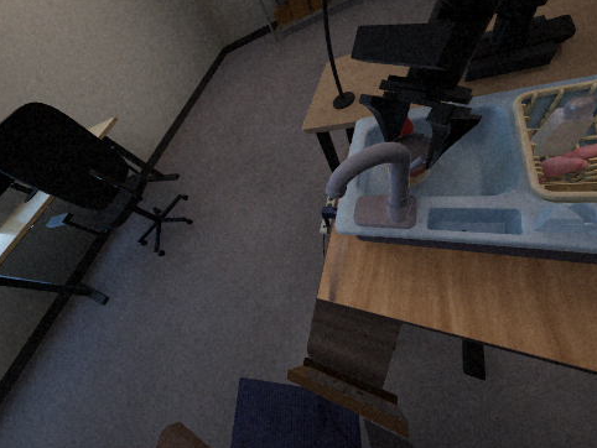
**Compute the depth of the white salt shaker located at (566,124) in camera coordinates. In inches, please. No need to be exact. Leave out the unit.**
11

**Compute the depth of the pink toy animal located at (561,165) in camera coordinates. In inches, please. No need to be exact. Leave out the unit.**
10

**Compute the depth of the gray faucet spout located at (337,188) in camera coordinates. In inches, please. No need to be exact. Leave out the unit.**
8

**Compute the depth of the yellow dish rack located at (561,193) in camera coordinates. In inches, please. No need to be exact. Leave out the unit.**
9

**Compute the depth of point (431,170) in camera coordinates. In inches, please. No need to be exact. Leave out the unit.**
15

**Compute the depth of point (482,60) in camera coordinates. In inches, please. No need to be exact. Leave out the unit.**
19

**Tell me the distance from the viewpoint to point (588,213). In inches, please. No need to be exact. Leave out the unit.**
9

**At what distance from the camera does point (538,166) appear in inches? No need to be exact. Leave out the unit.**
11

